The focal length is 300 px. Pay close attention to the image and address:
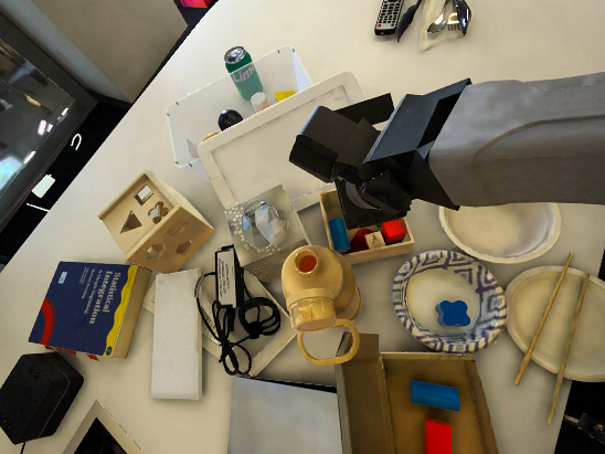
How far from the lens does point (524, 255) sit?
460mm

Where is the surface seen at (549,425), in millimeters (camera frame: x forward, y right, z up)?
(442, 319, -260)

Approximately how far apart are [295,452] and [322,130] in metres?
0.437

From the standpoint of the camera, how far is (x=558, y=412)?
1.461 ft

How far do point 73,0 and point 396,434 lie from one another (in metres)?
2.179

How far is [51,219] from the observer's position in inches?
29.89

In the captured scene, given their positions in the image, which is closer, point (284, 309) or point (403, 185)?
point (403, 185)

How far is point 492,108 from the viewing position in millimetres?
175

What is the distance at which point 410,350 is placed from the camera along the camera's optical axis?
19.62 inches

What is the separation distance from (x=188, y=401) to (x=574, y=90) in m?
0.636

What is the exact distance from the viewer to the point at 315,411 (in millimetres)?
436

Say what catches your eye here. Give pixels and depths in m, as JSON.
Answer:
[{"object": "wooden shape sorter", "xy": [166, 235], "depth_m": 0.529}, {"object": "patterned paper bowl", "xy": [449, 276], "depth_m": 0.522}, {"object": "blue thick book", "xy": [83, 309], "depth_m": 0.586}, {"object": "white rectangular block", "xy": [183, 319], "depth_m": 0.550}]

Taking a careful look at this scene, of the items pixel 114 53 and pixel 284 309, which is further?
pixel 114 53

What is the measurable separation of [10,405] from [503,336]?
2.876 ft

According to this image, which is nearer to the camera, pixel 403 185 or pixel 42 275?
pixel 403 185

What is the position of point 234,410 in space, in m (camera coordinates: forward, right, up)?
(0.495, -0.119, -0.305)

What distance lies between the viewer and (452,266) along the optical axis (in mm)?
513

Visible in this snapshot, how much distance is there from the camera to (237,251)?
469mm
